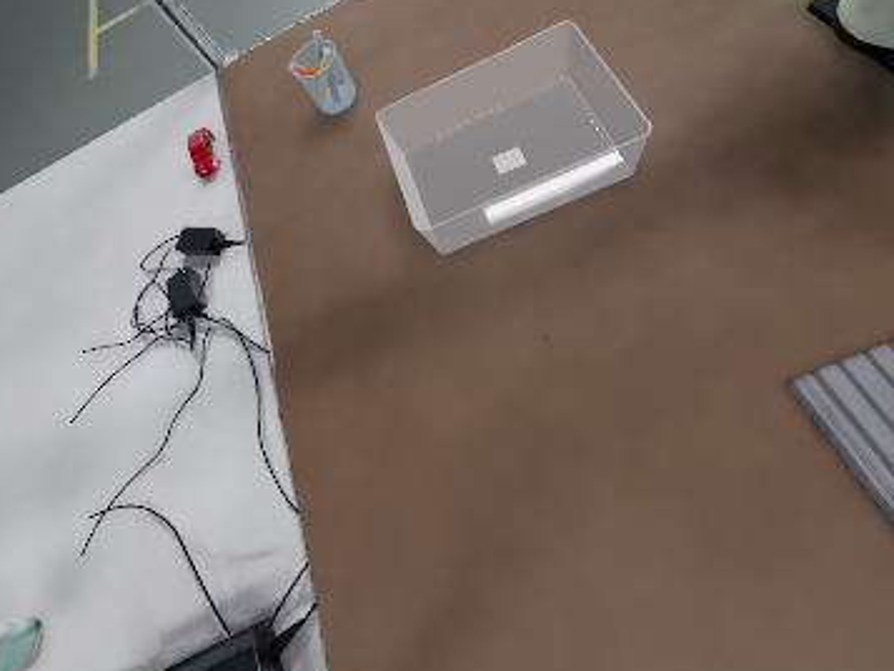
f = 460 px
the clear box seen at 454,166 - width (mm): 332
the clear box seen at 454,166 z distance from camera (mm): 758
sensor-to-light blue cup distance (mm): 830
